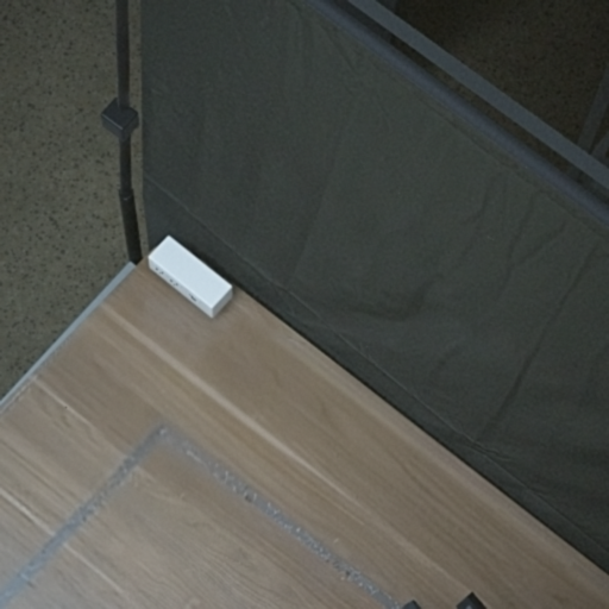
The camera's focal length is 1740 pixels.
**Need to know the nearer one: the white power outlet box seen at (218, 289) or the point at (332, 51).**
the point at (332, 51)

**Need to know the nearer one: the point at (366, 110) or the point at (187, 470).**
the point at (366, 110)

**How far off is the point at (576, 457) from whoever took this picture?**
around 2.46 m

